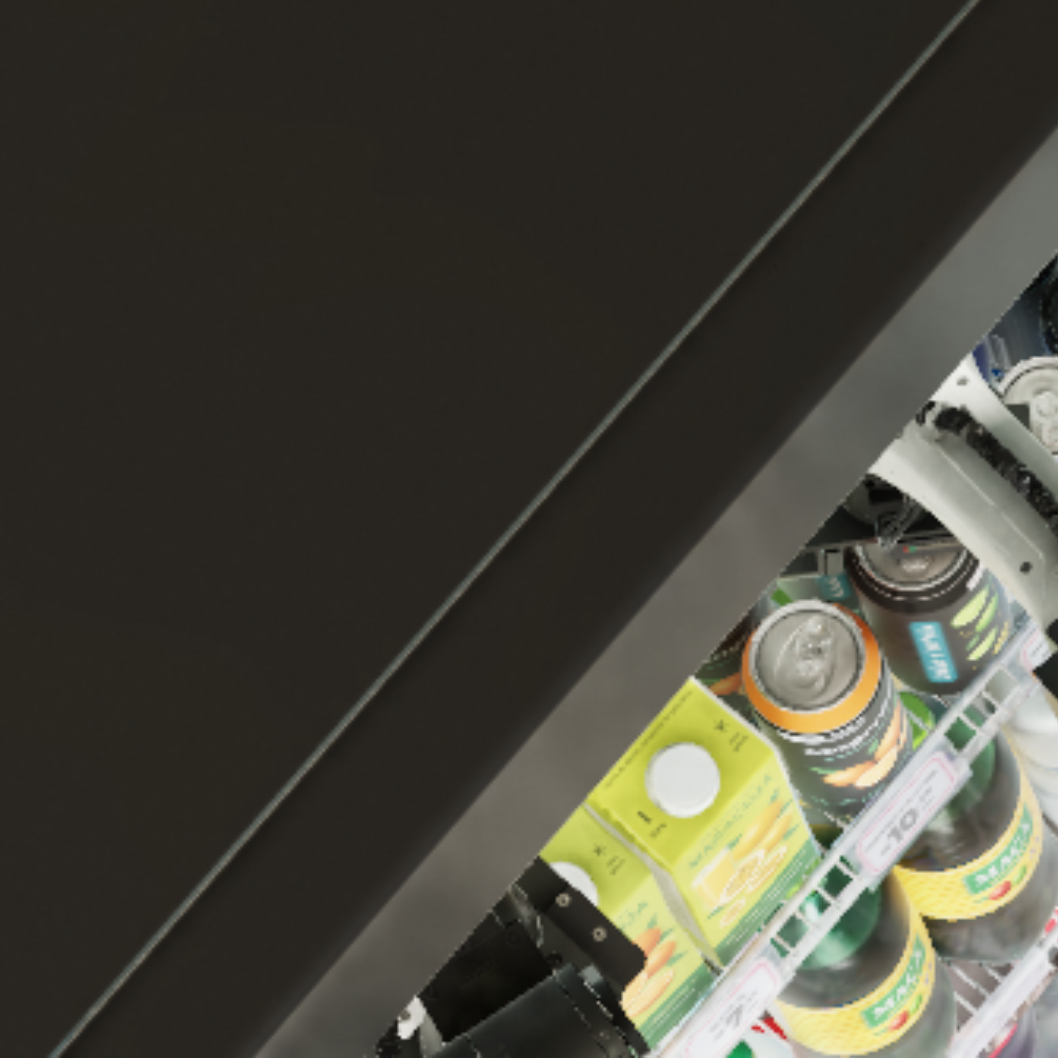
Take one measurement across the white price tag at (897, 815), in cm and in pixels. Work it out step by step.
Actual span ≈ 7.5 cm
Endpoints: (853, 868), (955, 748)
Apparent span = √((955 − 853)² + (868 − 748)²) = 157 px
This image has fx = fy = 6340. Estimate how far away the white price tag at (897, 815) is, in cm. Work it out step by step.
Depth = focal length × actual span / apparent span = 6340 × 7.5 / 157 = 302.9 cm
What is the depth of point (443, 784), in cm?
221.3
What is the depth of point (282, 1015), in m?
2.197
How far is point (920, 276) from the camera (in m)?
2.253
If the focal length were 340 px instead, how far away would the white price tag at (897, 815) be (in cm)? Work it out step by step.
Depth = focal length × actual span / apparent span = 340 × 7.5 / 157 = 16.2 cm
